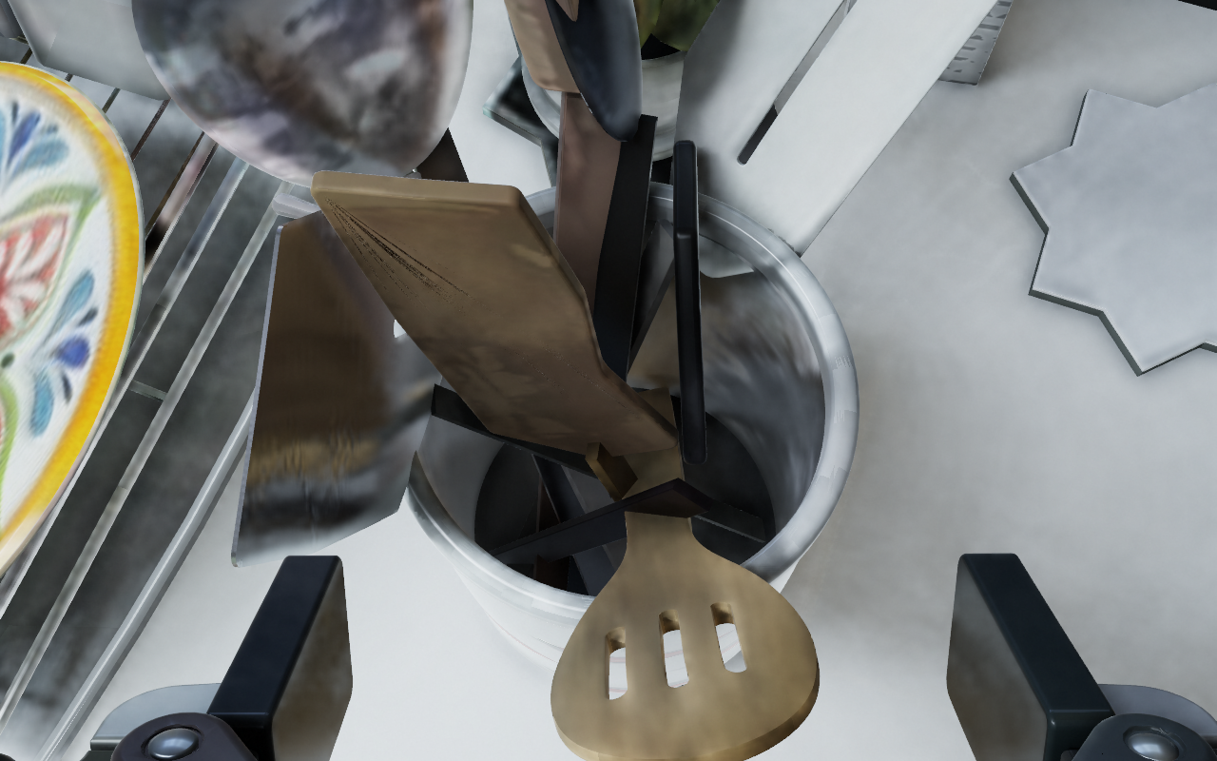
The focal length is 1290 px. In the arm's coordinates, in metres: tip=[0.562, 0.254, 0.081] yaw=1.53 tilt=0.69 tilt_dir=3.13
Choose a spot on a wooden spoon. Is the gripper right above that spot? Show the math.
Wooden spoon: pixel (634, 597)
Spot straight below the gripper: (646, 675)
Error right in the image ≈ -0.003 m
Error up in the image ≈ 0.024 m
Image right, in the arm's axes = (cos(yaw), sin(yaw)) = (cos(1.53), sin(1.53)) = (0.041, 0.999)
Image up, in the arm's axes = (-sin(yaw), cos(yaw)) = (-0.999, 0.041)
Move = error right * image right + error up * image up = -0.003 * (0.041, 0.999) + 0.024 * (-0.999, 0.041) = (-0.024, -0.002) m
Target = tip + move = (0.562, 0.254) + (-0.024, -0.002) = (0.538, 0.252) m
Distance to move = sqrt((-0.024)^2 + (-0.002)^2) = 0.024 m
Lined up (within 0.02 m)? 0.024 >= 0.02, so no
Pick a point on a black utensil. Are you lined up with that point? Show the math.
Black utensil: pixel (697, 439)
Spot straight below the gripper: (646, 675)
Error right in the image ≈ 0.016 m
Error up in the image ≈ 0.075 m
Image right, in the arm's axes = (cos(yaw), sin(yaw)) = (cos(1.53), sin(1.53)) = (0.041, 0.999)
Image up, in the arm's axes = (-sin(yaw), cos(yaw)) = (-0.999, 0.041)
Move = error right * image right + error up * image up = 0.016 * (0.041, 0.999) + 0.075 * (-0.999, 0.041) = (-0.074, 0.019) m
Target = tip + move = (0.562, 0.254) + (-0.074, 0.019) = (0.488, 0.273) m
Distance to move = sqrt((-0.074)^2 + 0.019^2) = 0.076 m
Lined up (within 0.02 m)? 0.076 >= 0.02, so no
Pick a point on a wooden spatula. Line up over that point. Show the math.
Wooden spatula: pixel (469, 298)
Spot straight below the gripper: (646, 675)
Error right in the image ≈ -0.042 m
Error up in the image ≈ 0.088 m
Image right, in the arm's axes = (cos(yaw), sin(yaw)) = (cos(1.53), sin(1.53)) = (0.041, 0.999)
Image up, in the arm's axes = (-sin(yaw), cos(yaw)) = (-0.999, 0.041)
Move = error right * image right + error up * image up = -0.042 * (0.041, 0.999) + 0.088 * (-0.999, 0.041) = (-0.090, -0.038) m
Target = tip + move = (0.562, 0.254) + (-0.090, -0.038) = (0.472, 0.216) m
Distance to move = sqrt((-0.090)^2 + (-0.038)^2) = 0.098 m
Lined up before the move (within 0.02 m)? 0.098 >= 0.02, so no
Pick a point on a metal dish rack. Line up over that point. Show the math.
Metal dish rack: pixel (204, 336)
Spot straight below the gripper: (646, 675)
Error right in the image ≈ -0.183 m
Error up in the image ≈ 0.164 m
Image right, in the arm's axes = (cos(yaw), sin(yaw)) = (cos(1.53), sin(1.53)) = (0.041, 0.999)
Image up, in the arm's axes = (-sin(yaw), cos(yaw)) = (-0.999, 0.041)
Move = error right * image right + error up * image up = -0.183 * (0.041, 0.999) + 0.164 * (-0.999, 0.041) = (-0.171, -0.176) m
Target = tip + move = (0.562, 0.254) + (-0.171, -0.176) = (0.391, 0.078) m
Distance to move = sqrt((-0.171)^2 + (-0.176)^2) = 0.245 m
Lined up before the move (within 0.02 m)? 0.245 >= 0.02, so no
